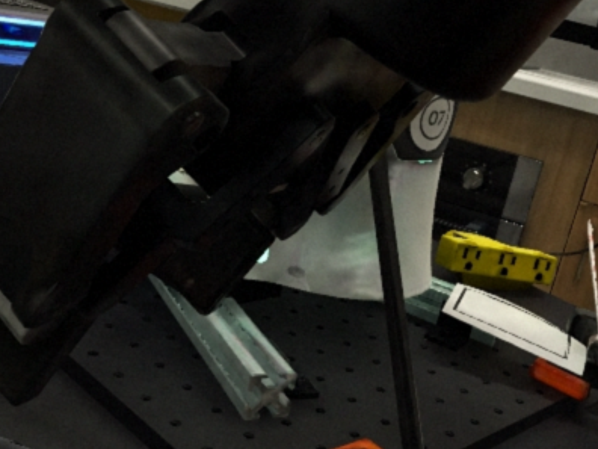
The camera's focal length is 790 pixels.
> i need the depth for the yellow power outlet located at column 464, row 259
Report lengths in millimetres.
680 mm
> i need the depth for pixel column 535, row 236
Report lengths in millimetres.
1503 mm
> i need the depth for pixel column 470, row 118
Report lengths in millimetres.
1520 mm
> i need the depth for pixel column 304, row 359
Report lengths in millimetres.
476 mm
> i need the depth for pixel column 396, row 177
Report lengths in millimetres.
448 mm
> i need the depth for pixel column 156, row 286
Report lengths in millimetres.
528 mm
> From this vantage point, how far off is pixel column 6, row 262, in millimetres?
147 mm
